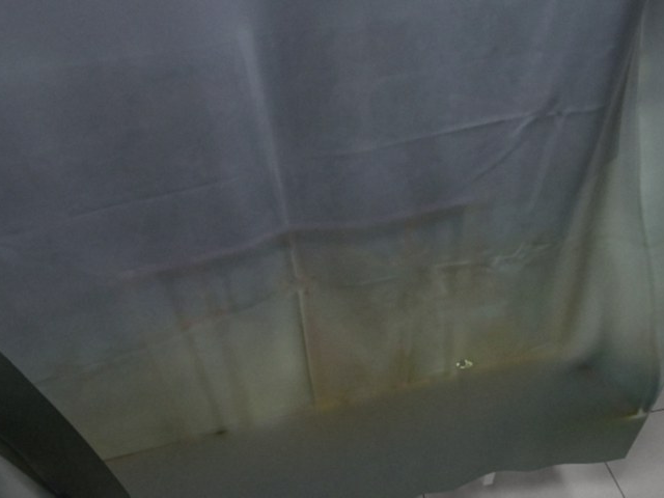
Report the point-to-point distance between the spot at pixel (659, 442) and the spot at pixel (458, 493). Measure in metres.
0.7 m
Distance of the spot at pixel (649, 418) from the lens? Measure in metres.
1.7 m
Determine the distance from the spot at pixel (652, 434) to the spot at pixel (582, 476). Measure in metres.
0.3 m
